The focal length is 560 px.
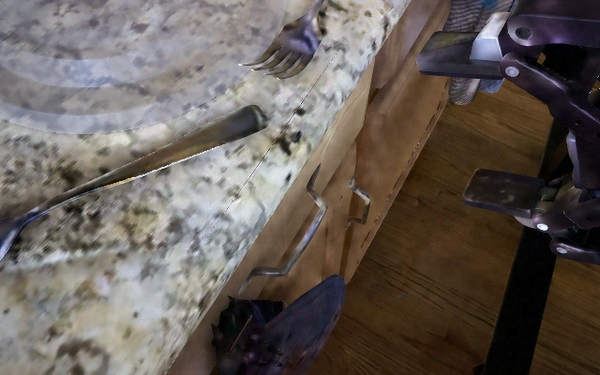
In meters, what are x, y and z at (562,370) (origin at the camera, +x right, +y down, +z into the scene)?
(0.528, 0.368, 1.119)

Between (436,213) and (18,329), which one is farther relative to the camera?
(436,213)

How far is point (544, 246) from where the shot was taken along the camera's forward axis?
3.816ft

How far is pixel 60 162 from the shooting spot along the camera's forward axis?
0.29m

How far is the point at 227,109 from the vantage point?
0.31 meters

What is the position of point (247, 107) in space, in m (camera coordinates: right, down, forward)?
(-0.029, -0.044, 0.306)

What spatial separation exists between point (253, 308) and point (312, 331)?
12.6 centimetres

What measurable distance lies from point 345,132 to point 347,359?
30.71 inches

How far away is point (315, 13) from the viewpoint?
33.7 cm

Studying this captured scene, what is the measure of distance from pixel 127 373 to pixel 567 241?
22.0cm

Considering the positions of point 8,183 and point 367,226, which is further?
point 367,226

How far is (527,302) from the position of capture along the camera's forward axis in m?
1.11

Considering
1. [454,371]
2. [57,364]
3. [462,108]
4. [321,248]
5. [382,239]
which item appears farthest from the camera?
[462,108]

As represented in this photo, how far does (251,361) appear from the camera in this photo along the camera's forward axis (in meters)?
0.39

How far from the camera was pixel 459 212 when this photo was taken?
129.1 centimetres

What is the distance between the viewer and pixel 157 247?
0.27 m

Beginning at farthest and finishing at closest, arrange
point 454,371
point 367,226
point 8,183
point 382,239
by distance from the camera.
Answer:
point 382,239, point 454,371, point 367,226, point 8,183

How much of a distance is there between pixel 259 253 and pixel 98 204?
0.439ft

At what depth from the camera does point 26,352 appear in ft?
0.81

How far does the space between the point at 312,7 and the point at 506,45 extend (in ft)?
0.51

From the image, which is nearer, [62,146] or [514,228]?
[62,146]

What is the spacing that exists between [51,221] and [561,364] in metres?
1.12

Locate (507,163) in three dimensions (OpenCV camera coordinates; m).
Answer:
(0.504, -0.058, 1.353)
